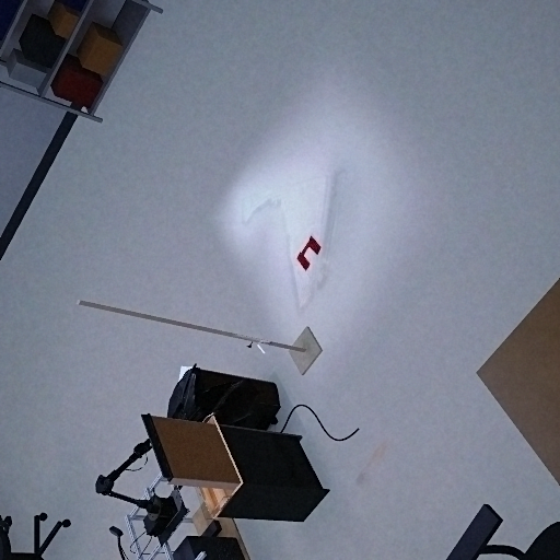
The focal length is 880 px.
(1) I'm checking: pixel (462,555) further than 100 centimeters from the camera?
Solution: yes
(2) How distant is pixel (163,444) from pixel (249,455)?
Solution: Pixel (163,444) lies at a distance from pixel (249,455) of about 47 centimeters.
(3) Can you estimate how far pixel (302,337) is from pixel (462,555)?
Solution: The Euclidean distance from pixel (462,555) to pixel (302,337) measures 197 centimeters.
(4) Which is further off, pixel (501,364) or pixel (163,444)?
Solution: Of pixel (501,364) and pixel (163,444), the one farther from the camera is pixel (163,444).
